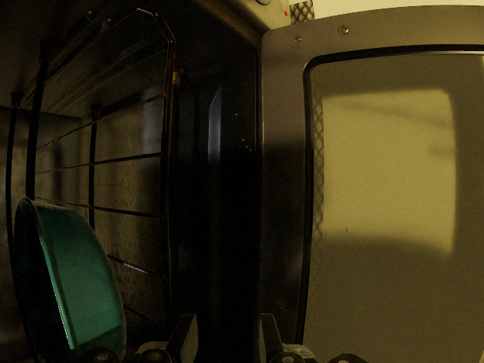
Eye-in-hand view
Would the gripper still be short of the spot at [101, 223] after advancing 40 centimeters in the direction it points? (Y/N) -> N.
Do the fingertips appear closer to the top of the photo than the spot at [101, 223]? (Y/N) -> N.
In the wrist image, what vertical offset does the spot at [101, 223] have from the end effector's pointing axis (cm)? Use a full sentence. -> The end-effector-frame vertical offset from the gripper line to the spot at [101, 223] comes out to 3.2 centimeters up.
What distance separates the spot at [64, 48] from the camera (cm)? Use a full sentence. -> The depth at the spot at [64, 48] is 13.1 centimeters.
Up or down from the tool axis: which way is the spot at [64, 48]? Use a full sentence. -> In the gripper frame, pointing straight at the spot at [64, 48] requires the gripper to move up.
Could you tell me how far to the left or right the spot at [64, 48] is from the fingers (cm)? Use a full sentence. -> The arm's lateral step to align the jaws with the spot at [64, 48] is 10.9 centimeters left.
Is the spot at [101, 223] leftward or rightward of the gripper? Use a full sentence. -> With the gripper as reference, the spot at [101, 223] sits to the left.
